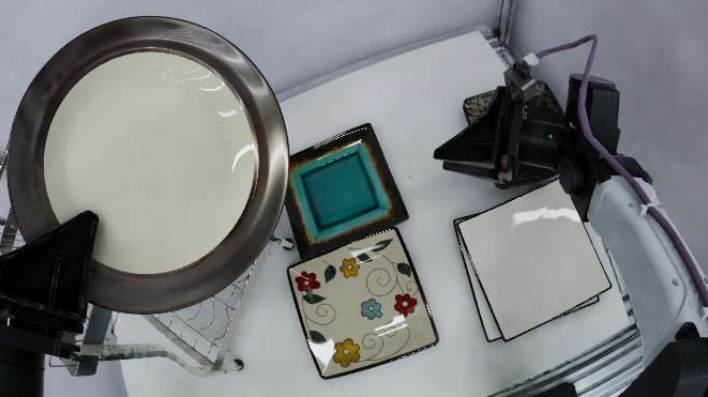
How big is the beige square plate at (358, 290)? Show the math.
True size ≈ 21.6 cm
Edge pixels: (301, 326), (420, 283)
Apparent size = sqrt((420 - 301)^2 + (326 - 283)^2) = 127 px
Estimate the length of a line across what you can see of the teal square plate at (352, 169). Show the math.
True size ≈ 20.4 cm
Edge pixels: (287, 211), (389, 170)
Apparent size = sqrt((389 - 287)^2 + (211 - 170)^2) = 110 px
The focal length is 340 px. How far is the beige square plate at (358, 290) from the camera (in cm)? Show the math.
Depth = focal length * true size / apparent size = 340 * 21.6 / 127 = 57.8 cm
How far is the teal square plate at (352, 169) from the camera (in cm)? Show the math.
Depth = focal length * true size / apparent size = 340 * 20.4 / 110 = 63.1 cm
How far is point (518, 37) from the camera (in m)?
0.653
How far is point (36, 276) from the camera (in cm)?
14.1
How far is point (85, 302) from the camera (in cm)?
15.4
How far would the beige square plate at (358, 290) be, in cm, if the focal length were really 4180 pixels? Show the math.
Depth = focal length * true size / apparent size = 4180 * 21.6 / 127 = 710.9 cm
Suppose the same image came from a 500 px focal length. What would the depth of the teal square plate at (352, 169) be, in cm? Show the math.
Depth = focal length * true size / apparent size = 500 * 20.4 / 110 = 92.7 cm
